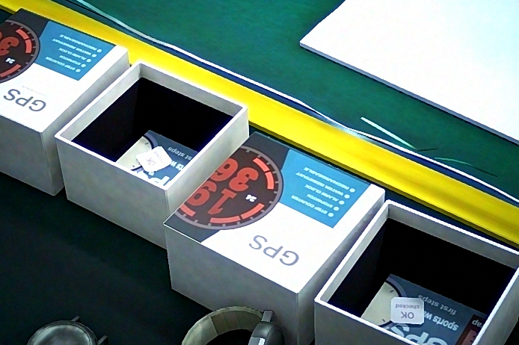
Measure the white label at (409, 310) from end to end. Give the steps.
Actual size ~ 2.0 cm
Edges: (391, 309), (423, 311)
Size in pixels = sqrt((423 - 391)**2 + (311 - 309)**2) = 32 px
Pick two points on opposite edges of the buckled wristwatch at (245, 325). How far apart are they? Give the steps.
Actual size ~ 5.6 cm
Edges: (192, 325), (279, 325)
Size in pixels = 279 - 192 = 87 px
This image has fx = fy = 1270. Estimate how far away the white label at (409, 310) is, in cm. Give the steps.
Depth = focal length * actual size / size in pixels = 1270 * 2.0 / 32 = 79.4 cm
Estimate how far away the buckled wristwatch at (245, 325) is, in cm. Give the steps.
Depth = focal length * actual size / size in pixels = 1270 * 5.6 / 87 = 81.7 cm
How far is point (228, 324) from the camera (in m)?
0.786
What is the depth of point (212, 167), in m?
0.847
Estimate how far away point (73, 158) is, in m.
0.848
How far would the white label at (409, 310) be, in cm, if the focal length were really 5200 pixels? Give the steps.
Depth = focal length * actual size / size in pixels = 5200 * 2.0 / 32 = 325.0 cm
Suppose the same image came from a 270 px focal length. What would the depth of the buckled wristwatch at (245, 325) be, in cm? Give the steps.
Depth = focal length * actual size / size in pixels = 270 * 5.6 / 87 = 17.4 cm
